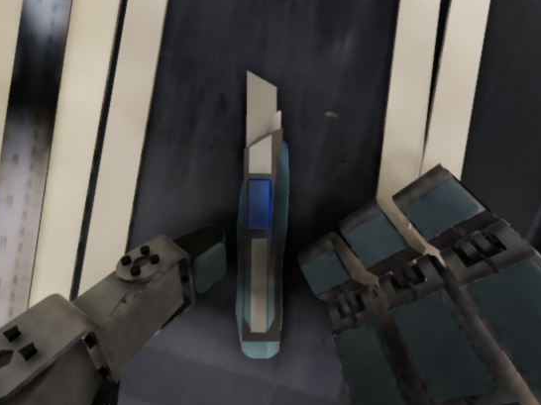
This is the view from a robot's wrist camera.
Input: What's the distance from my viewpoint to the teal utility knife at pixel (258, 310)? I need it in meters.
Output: In this image, the depth of the teal utility knife at pixel (258, 310) is roughly 0.155 meters.
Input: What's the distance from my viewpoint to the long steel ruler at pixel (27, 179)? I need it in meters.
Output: In this image, the depth of the long steel ruler at pixel (27, 179) is roughly 0.148 meters.
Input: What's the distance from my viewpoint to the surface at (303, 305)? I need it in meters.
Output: In this image, the depth of the surface at (303, 305) is roughly 0.172 meters.
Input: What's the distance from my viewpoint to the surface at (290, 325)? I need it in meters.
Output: In this image, the depth of the surface at (290, 325) is roughly 0.173 meters.
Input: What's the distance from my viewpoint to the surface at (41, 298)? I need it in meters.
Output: In this image, the depth of the surface at (41, 298) is roughly 0.159 meters.
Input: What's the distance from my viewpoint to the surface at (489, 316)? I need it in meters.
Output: In this image, the depth of the surface at (489, 316) is roughly 0.094 meters.
